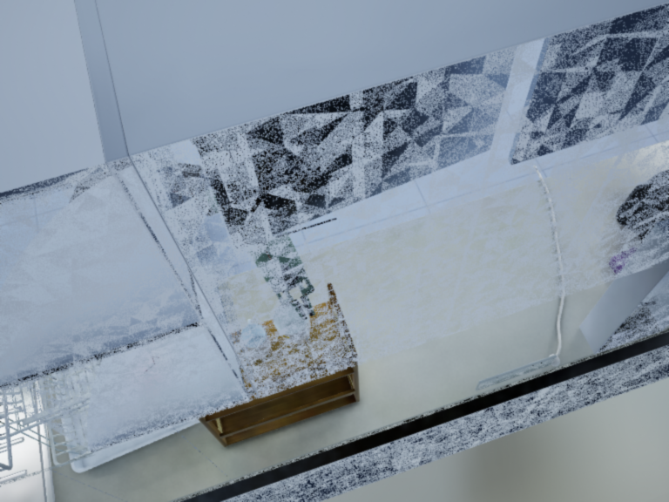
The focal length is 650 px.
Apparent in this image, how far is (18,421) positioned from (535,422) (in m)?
1.874

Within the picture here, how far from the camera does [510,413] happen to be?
8.635ft

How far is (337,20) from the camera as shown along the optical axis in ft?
2.083

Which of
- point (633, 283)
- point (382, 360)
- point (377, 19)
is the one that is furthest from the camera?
point (382, 360)

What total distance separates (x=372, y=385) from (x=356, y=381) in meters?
0.207

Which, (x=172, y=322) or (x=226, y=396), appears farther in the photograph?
(x=226, y=396)

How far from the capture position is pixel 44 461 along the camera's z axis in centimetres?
177.8

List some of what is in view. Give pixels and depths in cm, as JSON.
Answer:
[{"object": "metal wire rack", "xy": [8, 440], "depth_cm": 116.2}, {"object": "thin rectangular panel", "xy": [479, 385], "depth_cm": 172.1}]

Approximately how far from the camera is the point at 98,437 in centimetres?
113.2

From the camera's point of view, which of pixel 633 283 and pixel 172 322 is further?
pixel 633 283

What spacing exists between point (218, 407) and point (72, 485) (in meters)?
0.810

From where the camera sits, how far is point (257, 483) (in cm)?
193.7

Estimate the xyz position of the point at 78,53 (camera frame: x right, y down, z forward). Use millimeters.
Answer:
(-249, -192, 631)

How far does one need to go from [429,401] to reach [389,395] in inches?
4.42

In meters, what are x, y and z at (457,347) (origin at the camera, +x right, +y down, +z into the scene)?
(0.358, 0.279, 1.879)

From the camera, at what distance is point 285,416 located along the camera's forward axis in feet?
5.630

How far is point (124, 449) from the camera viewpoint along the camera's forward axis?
178.3 cm

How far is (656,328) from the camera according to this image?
187.7 centimetres
